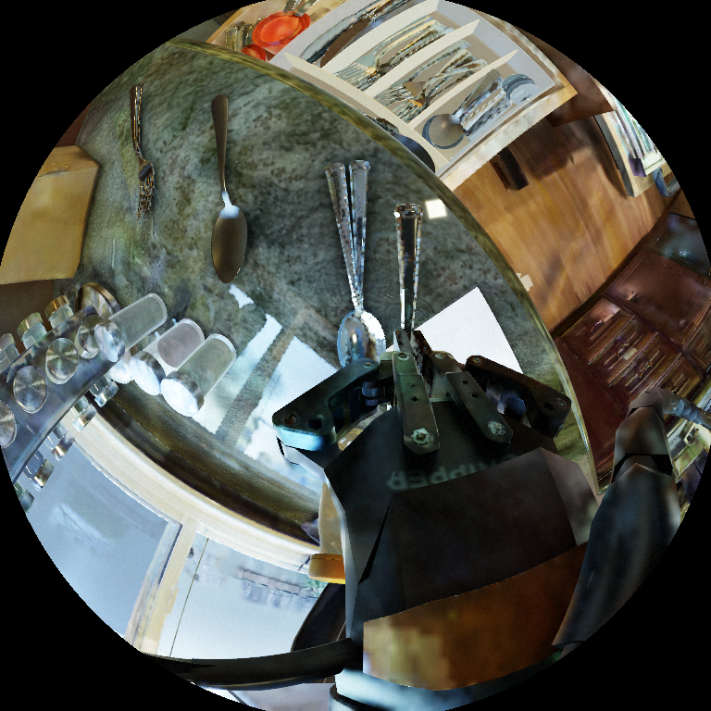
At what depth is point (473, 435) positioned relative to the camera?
7.5cm

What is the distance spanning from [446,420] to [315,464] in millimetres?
48

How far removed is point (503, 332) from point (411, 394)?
18.9cm

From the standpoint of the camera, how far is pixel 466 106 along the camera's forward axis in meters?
0.19

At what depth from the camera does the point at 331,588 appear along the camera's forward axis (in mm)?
399

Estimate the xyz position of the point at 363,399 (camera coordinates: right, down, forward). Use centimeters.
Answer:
(0.4, 2.2, 12.3)

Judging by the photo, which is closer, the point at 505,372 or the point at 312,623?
the point at 505,372

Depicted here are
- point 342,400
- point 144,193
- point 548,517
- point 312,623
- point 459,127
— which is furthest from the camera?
point 312,623

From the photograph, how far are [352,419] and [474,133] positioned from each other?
1.237 ft

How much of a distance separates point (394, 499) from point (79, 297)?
0.49 metres

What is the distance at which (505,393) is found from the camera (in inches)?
4.05

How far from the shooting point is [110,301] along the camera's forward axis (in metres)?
0.22

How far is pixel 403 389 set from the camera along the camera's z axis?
9.3cm

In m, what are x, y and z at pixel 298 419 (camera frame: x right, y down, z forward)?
(-0.020, 0.023, 0.085)

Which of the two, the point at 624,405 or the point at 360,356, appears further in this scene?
the point at 624,405

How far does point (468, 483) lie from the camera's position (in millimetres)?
40

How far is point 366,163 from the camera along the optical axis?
15.6cm
